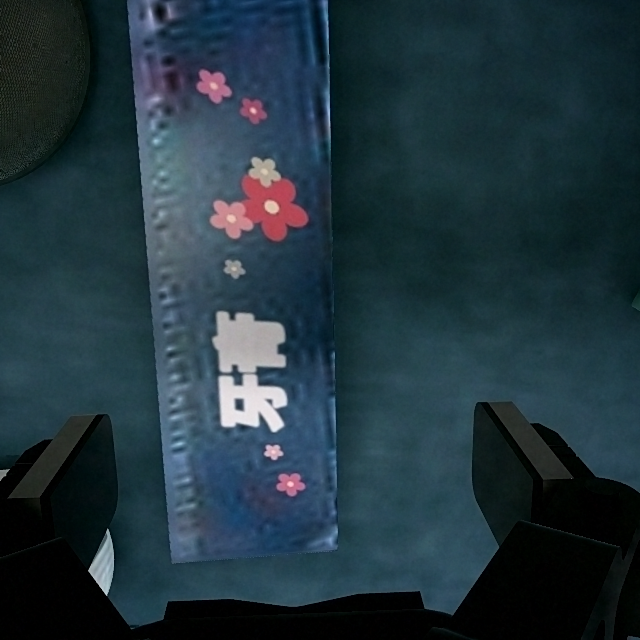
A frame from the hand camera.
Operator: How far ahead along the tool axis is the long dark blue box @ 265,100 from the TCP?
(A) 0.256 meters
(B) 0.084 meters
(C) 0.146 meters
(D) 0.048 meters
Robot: D
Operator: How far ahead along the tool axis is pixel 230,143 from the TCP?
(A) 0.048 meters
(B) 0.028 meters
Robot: A
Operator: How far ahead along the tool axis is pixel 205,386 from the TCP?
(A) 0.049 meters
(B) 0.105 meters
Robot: A
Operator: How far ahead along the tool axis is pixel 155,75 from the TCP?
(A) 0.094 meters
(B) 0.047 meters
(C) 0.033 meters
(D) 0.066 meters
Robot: B
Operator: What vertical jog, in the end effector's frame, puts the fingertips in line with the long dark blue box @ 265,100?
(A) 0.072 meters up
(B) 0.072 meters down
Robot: A
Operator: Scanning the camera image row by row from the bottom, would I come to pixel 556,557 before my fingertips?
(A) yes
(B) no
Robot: A
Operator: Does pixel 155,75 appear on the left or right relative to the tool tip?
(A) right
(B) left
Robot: B
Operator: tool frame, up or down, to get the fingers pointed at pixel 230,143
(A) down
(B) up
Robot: B
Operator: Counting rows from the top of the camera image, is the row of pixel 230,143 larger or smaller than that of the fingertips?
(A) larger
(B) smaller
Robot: B
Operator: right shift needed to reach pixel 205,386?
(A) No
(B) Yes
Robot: A
